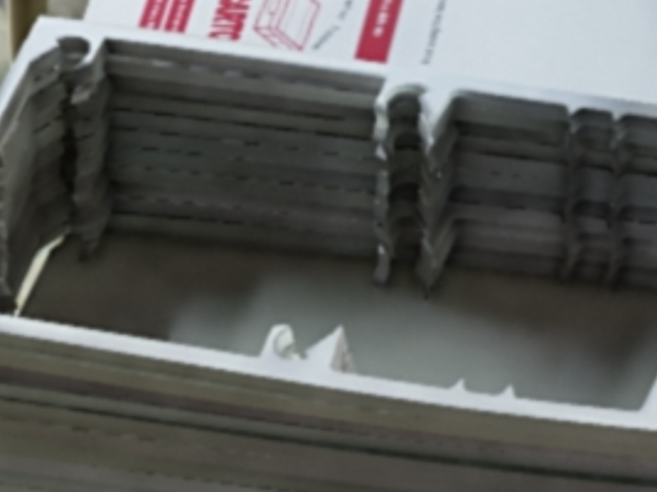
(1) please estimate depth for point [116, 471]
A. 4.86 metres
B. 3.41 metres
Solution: B
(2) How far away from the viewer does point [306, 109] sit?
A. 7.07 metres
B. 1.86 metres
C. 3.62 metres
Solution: C
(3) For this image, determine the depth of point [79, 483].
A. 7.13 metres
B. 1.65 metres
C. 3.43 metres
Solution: C
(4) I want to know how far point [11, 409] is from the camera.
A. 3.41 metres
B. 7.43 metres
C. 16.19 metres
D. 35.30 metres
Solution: A
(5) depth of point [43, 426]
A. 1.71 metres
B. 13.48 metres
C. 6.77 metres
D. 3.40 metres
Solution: D
